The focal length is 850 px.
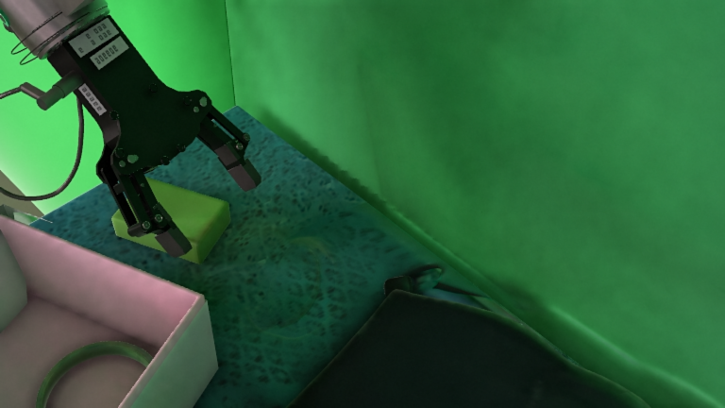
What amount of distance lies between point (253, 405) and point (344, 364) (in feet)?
0.222

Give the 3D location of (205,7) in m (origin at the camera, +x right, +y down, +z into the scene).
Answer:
(-0.145, -0.182, 0.784)

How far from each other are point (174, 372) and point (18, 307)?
16.5cm

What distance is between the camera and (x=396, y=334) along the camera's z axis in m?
0.599

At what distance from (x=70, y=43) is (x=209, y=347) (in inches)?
8.41

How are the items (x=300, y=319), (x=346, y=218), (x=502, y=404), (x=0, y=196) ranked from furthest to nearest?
(x=0, y=196) → (x=346, y=218) → (x=300, y=319) → (x=502, y=404)

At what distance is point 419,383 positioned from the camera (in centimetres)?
56.3

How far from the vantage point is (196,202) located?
2.208 ft

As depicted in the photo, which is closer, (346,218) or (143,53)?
(346,218)

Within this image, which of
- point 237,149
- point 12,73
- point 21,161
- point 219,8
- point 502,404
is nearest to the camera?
point 502,404

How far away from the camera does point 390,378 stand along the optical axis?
56.9 cm

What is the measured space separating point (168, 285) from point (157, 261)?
0.128 m

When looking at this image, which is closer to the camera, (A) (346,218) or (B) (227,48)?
(A) (346,218)

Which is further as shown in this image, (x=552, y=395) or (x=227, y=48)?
(x=227, y=48)

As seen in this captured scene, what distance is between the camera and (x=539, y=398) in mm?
548

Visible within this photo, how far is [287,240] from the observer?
0.681 m

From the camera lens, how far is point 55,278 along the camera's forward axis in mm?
600

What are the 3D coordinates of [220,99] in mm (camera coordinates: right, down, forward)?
(-144, -106, 859)

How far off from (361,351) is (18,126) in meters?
1.093

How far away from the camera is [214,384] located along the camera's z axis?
1.931ft

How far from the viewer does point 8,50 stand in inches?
50.95

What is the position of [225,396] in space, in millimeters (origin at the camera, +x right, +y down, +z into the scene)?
(-94, 132, 583)

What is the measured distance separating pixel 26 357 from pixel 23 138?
994 mm
